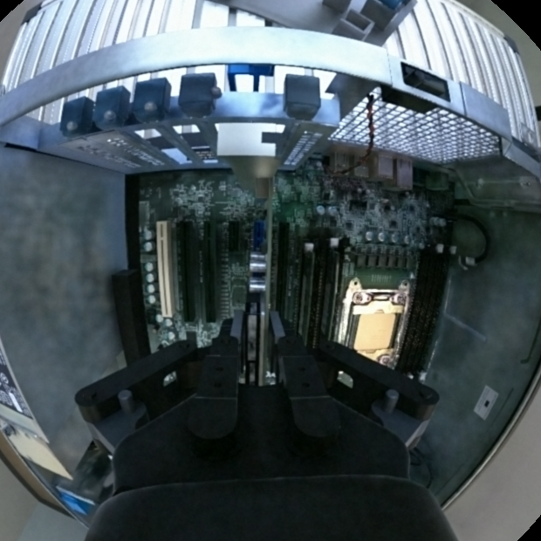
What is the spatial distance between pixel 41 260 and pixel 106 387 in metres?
0.094

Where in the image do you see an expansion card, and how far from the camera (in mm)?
(263, 164), 90 mm

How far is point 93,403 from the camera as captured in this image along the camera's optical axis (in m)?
0.058

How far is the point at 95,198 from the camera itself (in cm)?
15.6

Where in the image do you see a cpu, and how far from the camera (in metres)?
(376, 332), 0.236 metres

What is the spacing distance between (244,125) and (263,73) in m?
0.035

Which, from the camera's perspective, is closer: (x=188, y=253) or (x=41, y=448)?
(x=41, y=448)

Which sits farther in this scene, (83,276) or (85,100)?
(83,276)

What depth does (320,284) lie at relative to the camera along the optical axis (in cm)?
22.7

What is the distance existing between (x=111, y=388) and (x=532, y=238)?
27.8 centimetres

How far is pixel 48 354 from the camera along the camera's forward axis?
0.334 ft

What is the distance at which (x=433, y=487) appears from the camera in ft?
0.572

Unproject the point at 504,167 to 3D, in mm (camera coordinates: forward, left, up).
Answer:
(113, -165, 75)

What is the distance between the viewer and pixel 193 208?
20.5cm

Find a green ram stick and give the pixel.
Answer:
(327,318)

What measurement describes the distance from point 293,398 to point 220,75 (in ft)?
0.888

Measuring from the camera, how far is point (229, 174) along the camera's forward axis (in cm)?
20.1

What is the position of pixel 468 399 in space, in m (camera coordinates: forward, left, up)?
(0.176, -0.202, -0.125)

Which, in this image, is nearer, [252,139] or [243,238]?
[252,139]

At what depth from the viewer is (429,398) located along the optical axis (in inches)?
2.68
